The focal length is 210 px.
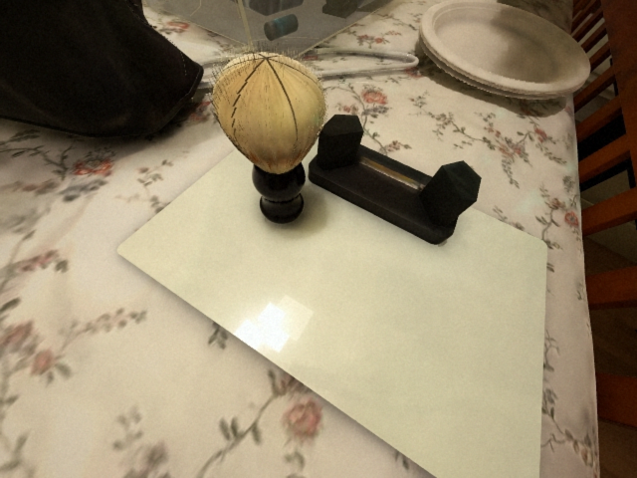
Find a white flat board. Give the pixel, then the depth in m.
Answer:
[379, 279], 0.161 m

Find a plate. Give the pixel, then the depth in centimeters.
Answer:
(490,50), 33.6 centimeters

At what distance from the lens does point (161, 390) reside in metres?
0.129

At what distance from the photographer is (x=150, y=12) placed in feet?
1.217

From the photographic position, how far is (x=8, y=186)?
0.178 m

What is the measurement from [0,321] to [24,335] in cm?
1.9

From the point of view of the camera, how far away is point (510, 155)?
0.259m

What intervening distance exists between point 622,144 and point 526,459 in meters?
0.388

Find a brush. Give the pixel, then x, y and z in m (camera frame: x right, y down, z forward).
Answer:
[280, 94], at (-0.016, -0.060, 0.086)

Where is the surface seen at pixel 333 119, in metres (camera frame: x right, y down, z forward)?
(0.012, -0.096, 0.168)

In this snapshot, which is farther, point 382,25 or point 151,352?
point 382,25

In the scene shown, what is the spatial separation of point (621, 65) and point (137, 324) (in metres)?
0.708

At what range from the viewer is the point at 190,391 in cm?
13.1

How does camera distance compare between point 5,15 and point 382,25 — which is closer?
point 5,15

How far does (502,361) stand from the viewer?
14.1 centimetres

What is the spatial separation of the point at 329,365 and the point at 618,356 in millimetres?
1671

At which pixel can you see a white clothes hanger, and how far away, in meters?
(328,48), 0.347 meters

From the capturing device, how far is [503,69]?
31.6 centimetres

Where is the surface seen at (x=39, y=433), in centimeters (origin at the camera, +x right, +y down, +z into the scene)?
(-15.1, 10.5, 11.3)

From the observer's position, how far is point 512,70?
316 mm
